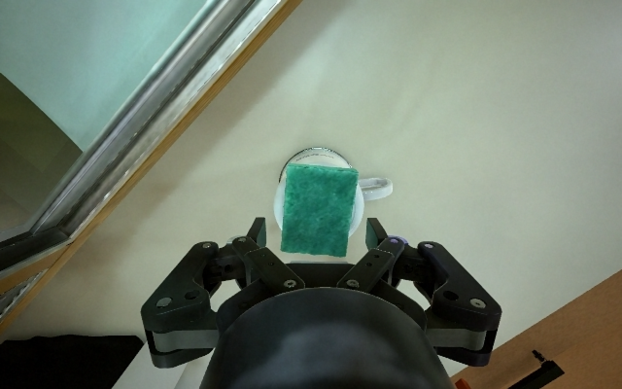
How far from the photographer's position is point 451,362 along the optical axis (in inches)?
16.21

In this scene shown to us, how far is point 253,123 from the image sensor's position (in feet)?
1.034

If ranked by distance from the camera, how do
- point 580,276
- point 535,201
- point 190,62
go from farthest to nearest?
point 580,276 → point 535,201 → point 190,62

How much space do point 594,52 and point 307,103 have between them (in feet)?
1.044

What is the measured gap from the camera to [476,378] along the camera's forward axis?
1.413m

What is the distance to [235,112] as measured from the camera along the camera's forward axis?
0.312m

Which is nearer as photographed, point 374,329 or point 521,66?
point 374,329

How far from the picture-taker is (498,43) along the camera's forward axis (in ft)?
0.951

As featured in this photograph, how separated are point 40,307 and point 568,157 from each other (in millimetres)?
742

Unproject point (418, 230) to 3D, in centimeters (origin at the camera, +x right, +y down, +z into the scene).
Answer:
(14.2, 4.8, 35.2)

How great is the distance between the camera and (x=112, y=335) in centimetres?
40.3

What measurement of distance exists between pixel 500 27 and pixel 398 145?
158mm

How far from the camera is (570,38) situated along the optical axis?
288 mm

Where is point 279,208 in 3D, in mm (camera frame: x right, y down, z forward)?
(-30, 13, 251)

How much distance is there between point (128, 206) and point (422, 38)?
1.333ft

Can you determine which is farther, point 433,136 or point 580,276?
point 580,276

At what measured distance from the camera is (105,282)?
0.378 metres
